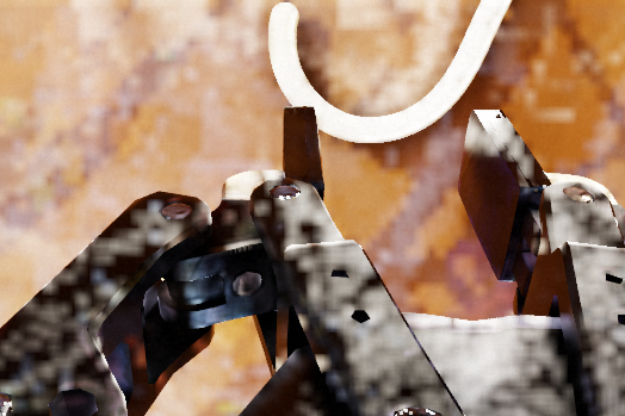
Along the tool axis, the white clothes hanger at pixel (280, 51) sits beyond the tool tip by 3.8 centimeters.
In the photo, the white clothes hanger at pixel (280, 51) is found to the left of the gripper.
Laterally, pixel (520, 13) lies away from the gripper tips by 4.4 centimeters to the right.
The forward offset of pixel (520, 13) from the gripper's fingertips along the approach axis is 5.3 centimeters.
